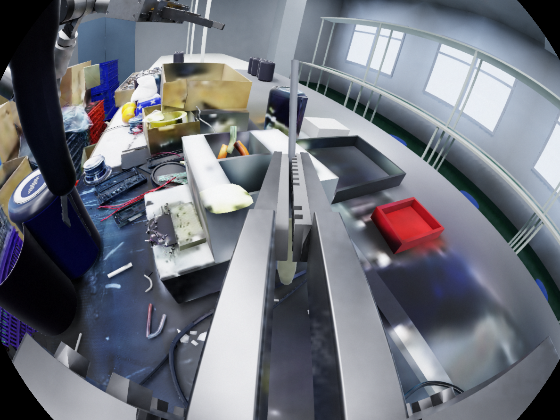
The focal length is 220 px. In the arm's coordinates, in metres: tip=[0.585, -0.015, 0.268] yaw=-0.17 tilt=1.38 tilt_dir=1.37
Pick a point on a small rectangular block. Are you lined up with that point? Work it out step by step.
Small rectangular block: at (190, 237)
Going straight down, the gripper lands at: (254, 320)
Gap right in the picture ≈ -0.082 m
Gap up in the picture ≈ 0.050 m
Picture right, in the arm's axes = (cos(yaw), sin(yaw)) = (cos(-0.17), sin(-0.17)) = (0.986, -0.169)
Picture up, in the arm's axes = (-sin(yaw), cos(yaw)) = (0.169, 0.986)
Move = gap right × picture right + gap up × picture up = -0.082 × (0.986, -0.169) + 0.050 × (0.169, 0.986) = (-0.072, 0.063) m
Goal = tip + move = (0.585, -0.015) + (-0.072, 0.063) = (0.513, 0.048) m
Distance to move = √((-0.072)² + 0.063²) = 0.096 m
Lined up (within 0.02 m)? 0.096 ≥ 0.02, so no
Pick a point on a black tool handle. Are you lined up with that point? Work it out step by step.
Black tool handle: at (60, 173)
Going straight down, the gripper lands at: (254, 320)
Gap right in the picture ≈ -0.198 m
Gap up in the picture ≈ 0.017 m
Picture right, in the arm's axes = (cos(yaw), sin(yaw)) = (cos(-0.17), sin(-0.17)) = (0.986, -0.169)
Picture up, in the arm's axes = (-sin(yaw), cos(yaw)) = (0.169, 0.986)
Move = gap right × picture right + gap up × picture up = -0.198 × (0.986, -0.169) + 0.017 × (0.169, 0.986) = (-0.192, 0.050) m
Goal = tip + move = (0.585, -0.015) + (-0.192, 0.050) = (0.393, 0.035) m
Distance to move = √((-0.192)² + 0.050²) = 0.198 m
Lined up (within 0.02 m)? 0.198 ≥ 0.02, so no
